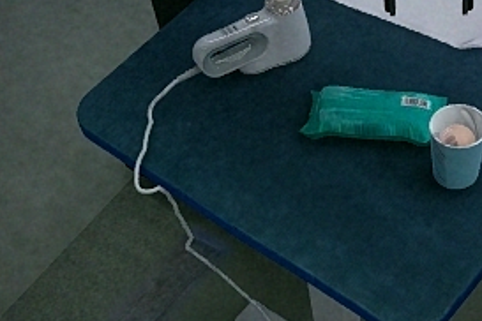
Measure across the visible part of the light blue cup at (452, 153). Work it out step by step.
Real span ~ 11.4 cm
Edges: (442, 184), (468, 106)
Apparent span = sqrt((468 - 442)**2 + (184 - 106)**2) = 82 px
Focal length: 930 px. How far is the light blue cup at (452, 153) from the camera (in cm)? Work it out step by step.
Distance = focal length * real span / apparent span = 930 * 11.4 / 82 = 129.3 cm
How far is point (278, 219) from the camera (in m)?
1.30
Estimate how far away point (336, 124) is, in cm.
135.5
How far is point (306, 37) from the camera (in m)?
1.47
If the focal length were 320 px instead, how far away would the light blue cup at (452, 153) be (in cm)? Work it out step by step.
Distance = focal length * real span / apparent span = 320 * 11.4 / 82 = 44.5 cm
